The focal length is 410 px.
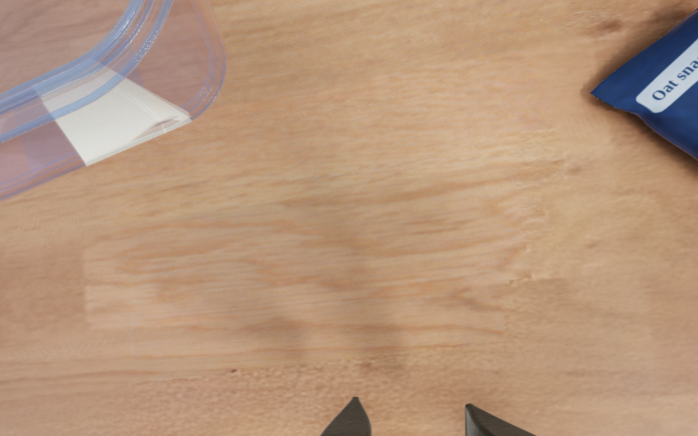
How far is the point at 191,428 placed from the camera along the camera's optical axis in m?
0.186

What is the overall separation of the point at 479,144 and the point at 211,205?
0.417 ft

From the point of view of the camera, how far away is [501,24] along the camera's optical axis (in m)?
0.183

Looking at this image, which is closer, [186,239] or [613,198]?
[613,198]

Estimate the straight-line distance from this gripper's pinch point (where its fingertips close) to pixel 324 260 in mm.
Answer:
78

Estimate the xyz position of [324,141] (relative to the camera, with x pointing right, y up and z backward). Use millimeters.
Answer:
(-11, 36, -189)

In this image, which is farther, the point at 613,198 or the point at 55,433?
the point at 55,433

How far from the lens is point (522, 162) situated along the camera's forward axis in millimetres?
176

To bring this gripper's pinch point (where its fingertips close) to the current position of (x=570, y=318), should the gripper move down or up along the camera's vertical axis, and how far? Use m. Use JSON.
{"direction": "up", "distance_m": 0.031}

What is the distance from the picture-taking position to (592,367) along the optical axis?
6.51 inches

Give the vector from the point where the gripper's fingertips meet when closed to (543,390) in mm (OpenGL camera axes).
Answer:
(57, 2, -29)

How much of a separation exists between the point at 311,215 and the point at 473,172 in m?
0.075

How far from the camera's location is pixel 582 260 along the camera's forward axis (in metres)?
0.169

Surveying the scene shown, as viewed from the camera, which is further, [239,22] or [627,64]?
[239,22]

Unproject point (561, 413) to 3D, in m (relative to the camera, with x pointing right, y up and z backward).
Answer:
(0.087, -0.080, -0.165)

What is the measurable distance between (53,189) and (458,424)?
0.734 feet

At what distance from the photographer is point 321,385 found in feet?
0.589

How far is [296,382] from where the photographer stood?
0.181m

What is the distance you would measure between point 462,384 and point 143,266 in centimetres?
15.6

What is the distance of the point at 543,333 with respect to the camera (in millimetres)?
169

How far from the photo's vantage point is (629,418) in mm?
162

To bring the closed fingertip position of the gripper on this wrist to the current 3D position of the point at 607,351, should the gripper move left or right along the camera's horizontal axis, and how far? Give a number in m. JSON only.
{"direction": "right", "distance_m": 0.082}

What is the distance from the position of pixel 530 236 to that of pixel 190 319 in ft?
0.518

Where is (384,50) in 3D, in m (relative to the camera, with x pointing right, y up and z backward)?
(0.017, 0.078, -0.189)

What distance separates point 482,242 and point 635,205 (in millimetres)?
64
